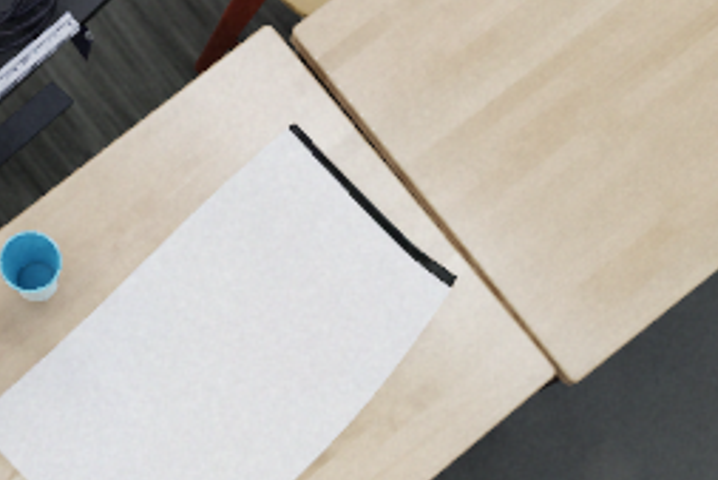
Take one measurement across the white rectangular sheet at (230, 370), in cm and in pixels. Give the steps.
True size: about 33.6 cm
Endpoints: (136, 270), (314, 459)
Apparent size = sqrt((314 - 136)^2 + (459 - 270)^2) = 260 px
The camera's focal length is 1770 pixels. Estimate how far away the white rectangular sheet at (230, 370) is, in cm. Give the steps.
Distance = focal length * true size / apparent size = 1770 * 33.6 / 260 = 228.7 cm
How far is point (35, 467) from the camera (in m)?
2.252
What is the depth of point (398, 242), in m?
2.329
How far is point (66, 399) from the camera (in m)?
2.267
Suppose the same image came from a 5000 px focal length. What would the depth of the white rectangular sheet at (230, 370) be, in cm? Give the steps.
Distance = focal length * true size / apparent size = 5000 * 33.6 / 260 = 646.2 cm
